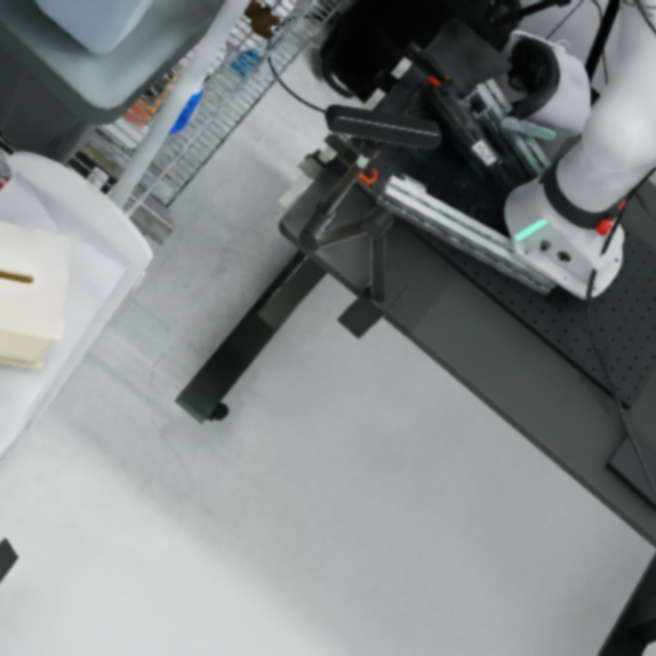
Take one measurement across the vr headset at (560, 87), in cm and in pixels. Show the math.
Physical size ≈ 12.3 cm
Opposite edges: (521, 83), (590, 91)
Size in the image = √((590 - 521)² + (91 - 83)²) = 69 px
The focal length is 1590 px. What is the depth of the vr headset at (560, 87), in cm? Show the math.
Depth = focal length · physical size / size in the image = 1590 · 12.3 / 69 = 283.4 cm
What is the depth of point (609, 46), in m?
3.519
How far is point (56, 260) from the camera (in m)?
2.224
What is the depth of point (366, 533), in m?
3.288
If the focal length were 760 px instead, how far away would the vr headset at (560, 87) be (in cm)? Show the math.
Depth = focal length · physical size / size in the image = 760 · 12.3 / 69 = 135.5 cm
